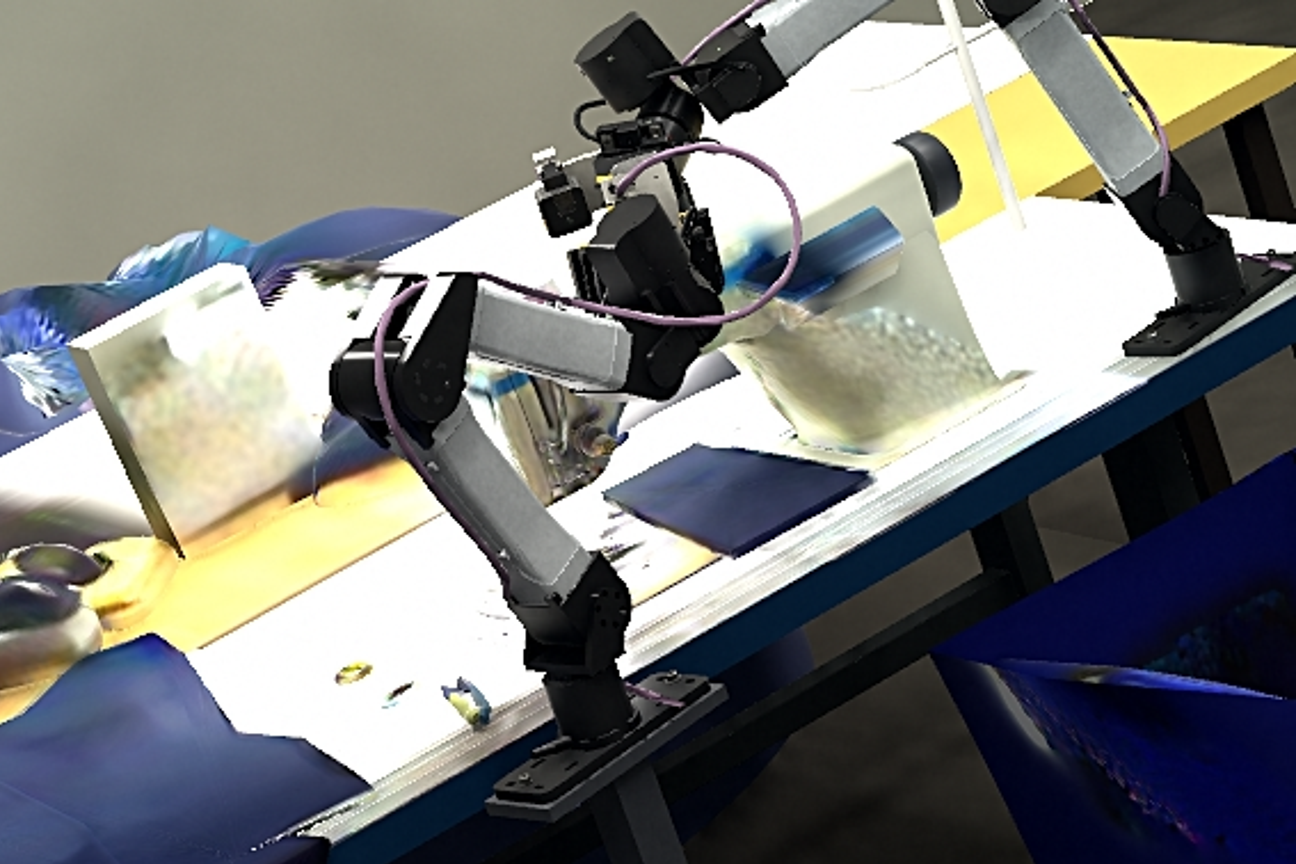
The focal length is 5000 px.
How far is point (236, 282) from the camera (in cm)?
487.6
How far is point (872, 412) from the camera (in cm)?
447.6
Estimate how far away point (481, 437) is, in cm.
393.2
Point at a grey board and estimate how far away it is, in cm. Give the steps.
Position in the image: (174, 360)
Endpoints: (152, 299), (256, 523)
Apparent span = sqrt((256 - 152)^2 + (523 - 299)^2) = 247 px
Real span: about 24.3 cm
Depth = focal length * real span / apparent span = 5000 * 24.3 / 247 = 491.9 cm
